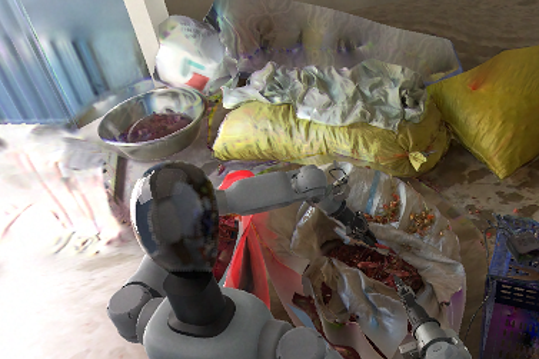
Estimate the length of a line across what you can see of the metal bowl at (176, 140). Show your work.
Physical span: about 61.0 cm
Edges: (103, 140), (207, 110)
Span in the image = sqrt((207 - 103)^2 + (140 - 110)^2) = 108 px
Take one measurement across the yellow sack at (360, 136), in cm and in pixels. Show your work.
Physical span: about 125.4 cm
Edges: (218, 129), (448, 141)
Span in the image = sqrt((448 - 218)^2 + (141 - 129)^2) = 230 px
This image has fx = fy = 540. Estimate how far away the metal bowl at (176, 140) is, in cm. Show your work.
Depth = focal length * physical span / span in the image = 540 * 61.0 / 108 = 305.0 cm
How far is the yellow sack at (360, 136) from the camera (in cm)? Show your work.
Depth = focal length * physical span / span in the image = 540 * 125.4 / 230 = 294.4 cm
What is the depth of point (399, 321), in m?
1.519
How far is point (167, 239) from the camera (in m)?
0.911
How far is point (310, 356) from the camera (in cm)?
103.3
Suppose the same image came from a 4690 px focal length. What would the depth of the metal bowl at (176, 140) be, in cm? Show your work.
Depth = focal length * physical span / span in the image = 4690 * 61.0 / 108 = 2649.0 cm
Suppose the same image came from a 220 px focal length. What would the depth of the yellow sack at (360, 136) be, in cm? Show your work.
Depth = focal length * physical span / span in the image = 220 * 125.4 / 230 = 119.9 cm
